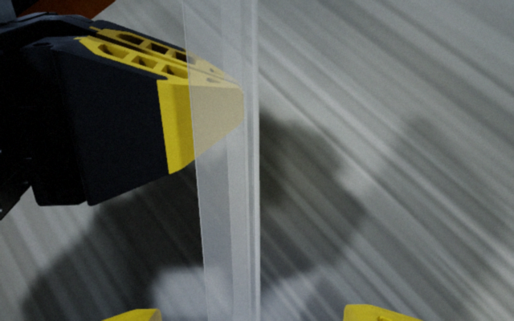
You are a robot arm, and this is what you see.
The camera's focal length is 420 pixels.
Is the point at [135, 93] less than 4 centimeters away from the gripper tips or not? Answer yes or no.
no

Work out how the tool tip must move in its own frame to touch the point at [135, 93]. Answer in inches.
Shift 1.5 inches left, 1.3 inches up and 2.8 inches forward.

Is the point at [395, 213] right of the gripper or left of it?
The point at [395, 213]? right.

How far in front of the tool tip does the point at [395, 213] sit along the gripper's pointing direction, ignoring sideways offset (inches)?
Close to 7.3 inches.

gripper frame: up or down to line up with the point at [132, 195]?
To aim directly at the point at [132, 195], the end effector must shift, in its own frame, down.

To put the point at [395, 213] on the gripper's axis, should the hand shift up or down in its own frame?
In the tool frame, pointing straight at the point at [395, 213] requires the gripper to move down.

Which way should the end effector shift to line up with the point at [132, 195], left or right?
Going by the photo, left.

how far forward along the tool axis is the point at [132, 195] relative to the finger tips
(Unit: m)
Close to 0.236 meters.

